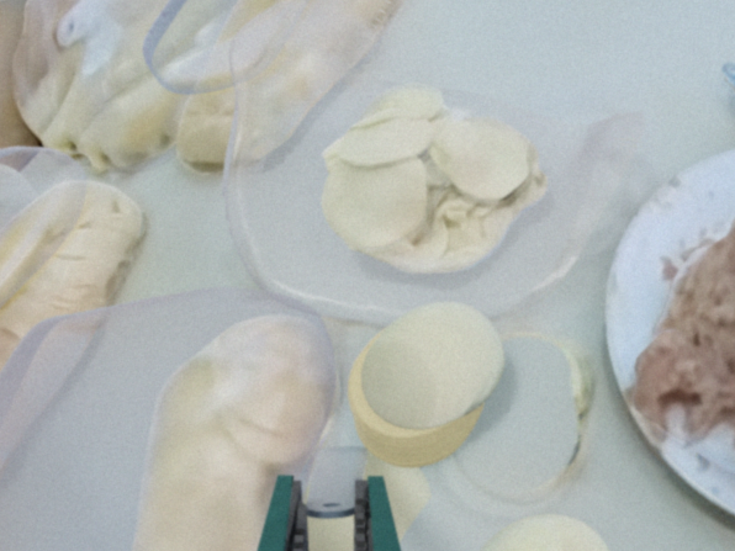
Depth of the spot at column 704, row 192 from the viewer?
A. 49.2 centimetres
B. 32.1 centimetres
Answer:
B
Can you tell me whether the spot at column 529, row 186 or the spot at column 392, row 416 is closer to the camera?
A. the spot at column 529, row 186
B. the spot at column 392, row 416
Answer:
B
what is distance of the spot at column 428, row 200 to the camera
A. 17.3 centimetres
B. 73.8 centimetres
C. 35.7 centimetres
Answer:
C
